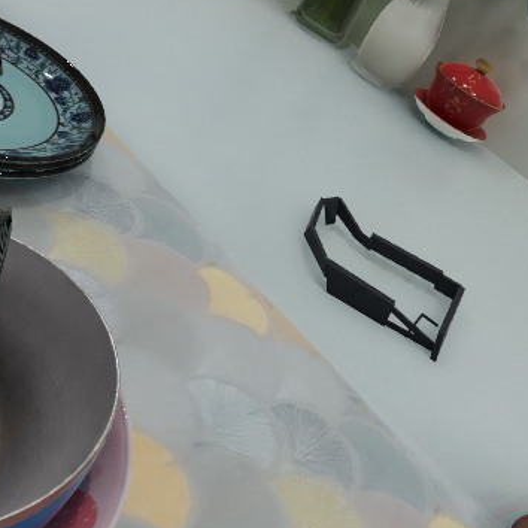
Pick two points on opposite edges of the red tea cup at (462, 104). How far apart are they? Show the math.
Actual size ≈ 8.9 cm
Edge pixels: (431, 83), (486, 120)
Size in pixels = √((486 − 431)² + (120 − 83)²) = 66 px
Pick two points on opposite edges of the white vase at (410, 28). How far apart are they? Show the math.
Actual size ≈ 8.6 cm
Edge pixels: (381, 11), (435, 43)
Size in pixels = √((435 − 381)² + (43 − 11)²) = 63 px
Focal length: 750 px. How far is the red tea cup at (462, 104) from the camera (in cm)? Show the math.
Distance from the camera = focal length × actual size ÷ size in pixels = 750 × 8.9 ÷ 66 = 101.1 cm
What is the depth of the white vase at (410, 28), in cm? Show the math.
Distance from the camera = focal length × actual size ÷ size in pixels = 750 × 8.6 ÷ 63 = 102.4 cm
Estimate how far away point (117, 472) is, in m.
0.24
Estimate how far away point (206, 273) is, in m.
0.47
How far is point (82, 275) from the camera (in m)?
0.41
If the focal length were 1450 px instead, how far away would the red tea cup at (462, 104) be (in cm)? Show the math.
Distance from the camera = focal length × actual size ÷ size in pixels = 1450 × 8.9 ÷ 66 = 195.5 cm
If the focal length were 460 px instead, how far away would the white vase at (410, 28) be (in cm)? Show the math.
Distance from the camera = focal length × actual size ÷ size in pixels = 460 × 8.6 ÷ 63 = 62.8 cm
